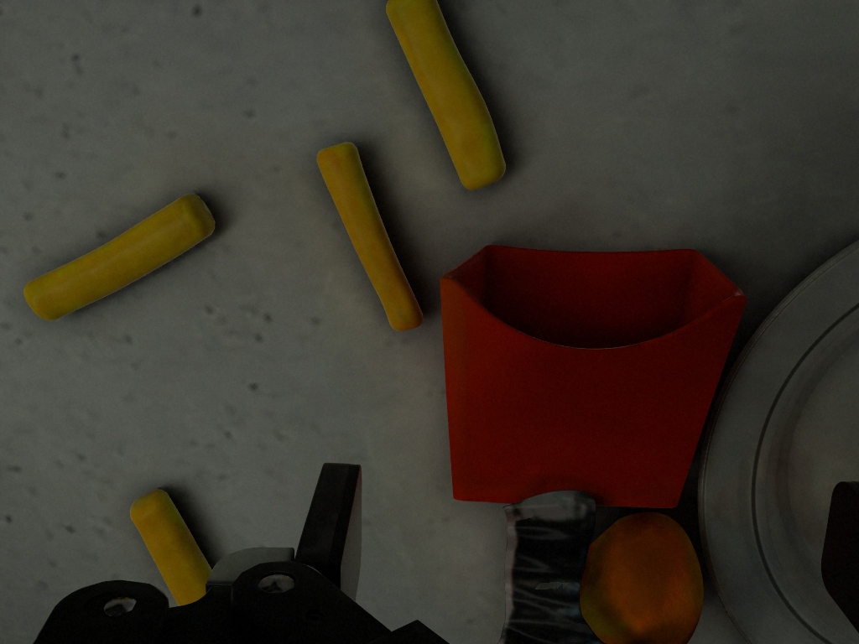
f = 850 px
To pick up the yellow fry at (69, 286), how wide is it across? About 1.3 centimetres
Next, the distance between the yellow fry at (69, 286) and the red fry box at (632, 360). About 14.8 centimetres
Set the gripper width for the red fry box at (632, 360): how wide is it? About 6.7 centimetres
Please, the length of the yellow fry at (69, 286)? About 5.5 centimetres
